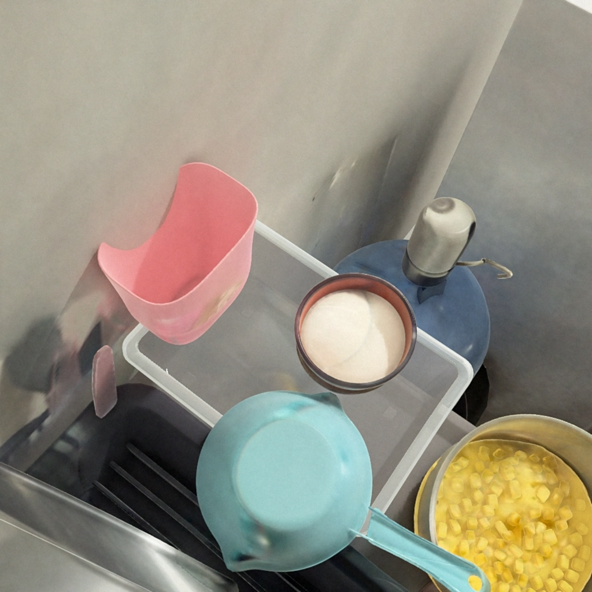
**Question:** Distance from the point at (x=447, y=227) to the point at (x=50, y=568)? Use centimetres.
**Answer:** 60.1 cm

**Question:** Distance from the light blue scoop located at (x=282, y=499) to the pink container located at (x=169, y=276)? Use centimetres.
**Answer:** 26.8 cm

**Question:** Distance from the reddish-brown bowl located at (x=341, y=319) to the point at (x=85, y=576)? Use centimetres.
**Answer:** 32.9 cm

**Question:** Distance from the point at (x=457, y=544) to the point at (x=244, y=259)? Use centimetres.
**Answer:** 37.5 cm

**Question:** Distance from the point at (x=318, y=315) to the point at (x=194, y=267)? Use centimetres.
**Answer:** 14.6 cm

